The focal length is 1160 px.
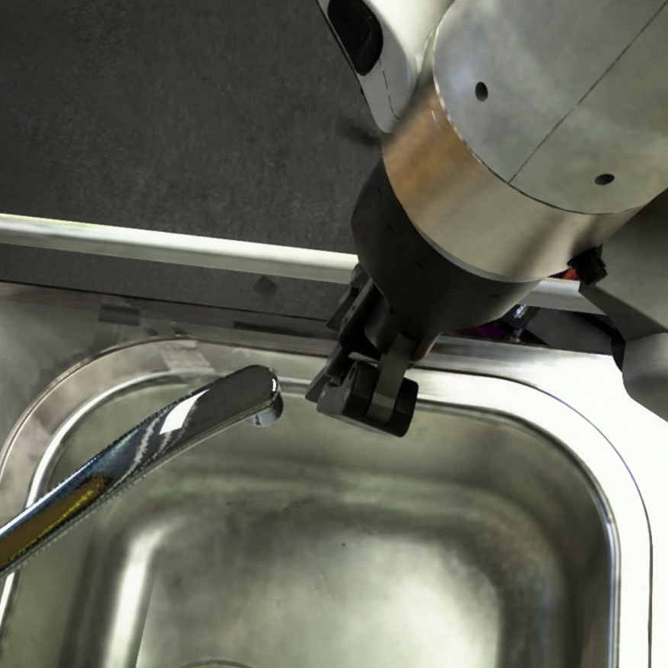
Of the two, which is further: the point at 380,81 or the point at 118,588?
the point at 118,588

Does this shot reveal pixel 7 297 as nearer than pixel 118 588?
Yes

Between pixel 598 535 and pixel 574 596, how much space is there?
0.080 m

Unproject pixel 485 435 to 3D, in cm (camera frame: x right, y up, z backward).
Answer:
(9.7, -6.5, -73.8)

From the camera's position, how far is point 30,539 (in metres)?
0.594

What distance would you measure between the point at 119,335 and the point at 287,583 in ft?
0.718

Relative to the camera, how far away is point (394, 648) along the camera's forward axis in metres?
0.796

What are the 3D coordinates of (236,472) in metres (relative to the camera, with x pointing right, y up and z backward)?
(-0.070, -0.100, -0.834)

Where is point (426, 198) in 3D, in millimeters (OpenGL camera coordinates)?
(29, 43, -369)

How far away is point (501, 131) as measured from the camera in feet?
1.089

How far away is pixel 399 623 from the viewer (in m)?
0.804

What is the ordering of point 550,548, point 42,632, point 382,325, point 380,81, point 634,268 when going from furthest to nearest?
point 550,548 > point 42,632 > point 382,325 > point 634,268 > point 380,81

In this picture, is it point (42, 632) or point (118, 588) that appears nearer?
point (42, 632)

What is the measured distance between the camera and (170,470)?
831 mm

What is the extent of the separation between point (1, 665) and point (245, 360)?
0.232 m

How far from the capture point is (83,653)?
77.8cm

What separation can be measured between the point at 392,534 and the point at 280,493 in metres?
0.086

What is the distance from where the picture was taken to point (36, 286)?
763mm

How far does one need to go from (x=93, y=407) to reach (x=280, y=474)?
16.7cm

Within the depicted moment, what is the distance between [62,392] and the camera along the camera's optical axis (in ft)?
2.370

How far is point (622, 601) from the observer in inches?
25.87

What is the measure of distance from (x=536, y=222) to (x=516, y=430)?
38.1 cm

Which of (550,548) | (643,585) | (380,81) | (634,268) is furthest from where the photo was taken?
(550,548)
